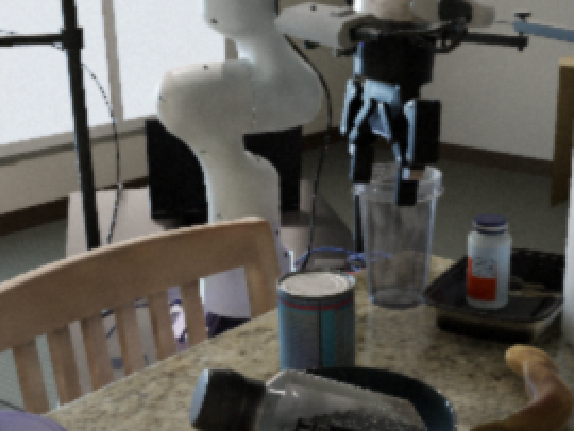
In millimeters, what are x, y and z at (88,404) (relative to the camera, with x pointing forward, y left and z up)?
(939, 187, -181)

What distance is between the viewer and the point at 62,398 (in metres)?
1.108

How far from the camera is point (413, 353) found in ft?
3.330

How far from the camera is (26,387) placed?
1063 mm

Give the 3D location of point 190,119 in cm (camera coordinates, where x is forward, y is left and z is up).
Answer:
(141.0, 13.5, 13.5)

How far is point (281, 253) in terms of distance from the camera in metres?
1.539

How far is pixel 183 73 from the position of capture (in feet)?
4.640

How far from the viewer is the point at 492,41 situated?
5.433 feet

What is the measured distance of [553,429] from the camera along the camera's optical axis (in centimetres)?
82.5

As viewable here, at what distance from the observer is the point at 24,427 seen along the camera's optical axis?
21.61 inches

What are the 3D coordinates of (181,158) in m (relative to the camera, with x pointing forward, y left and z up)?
(2.171, 0.226, 0.124)

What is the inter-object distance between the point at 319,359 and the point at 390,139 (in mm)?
217

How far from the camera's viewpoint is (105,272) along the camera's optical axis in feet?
3.707

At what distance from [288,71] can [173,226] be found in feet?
2.712
